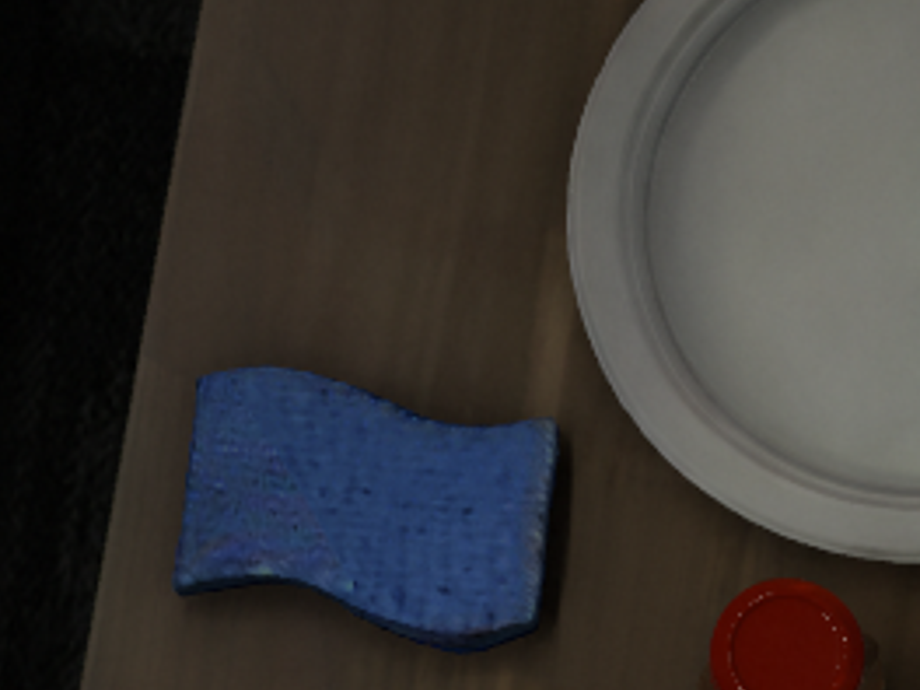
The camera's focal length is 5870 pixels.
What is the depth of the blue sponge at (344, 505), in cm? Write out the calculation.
Actual size ≈ 11.0 cm
Endpoints: (185, 475), (545, 543)
Size in the image = sqrt((545 - 185)^2 + (543 - 475)^2) = 366 px
Distance from the camera = focal length * actual size / size in the image = 5870 * 11.0 / 366 = 176.4 cm
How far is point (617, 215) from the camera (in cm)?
177.8
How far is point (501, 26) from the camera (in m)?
1.807
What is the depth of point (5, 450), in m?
2.878
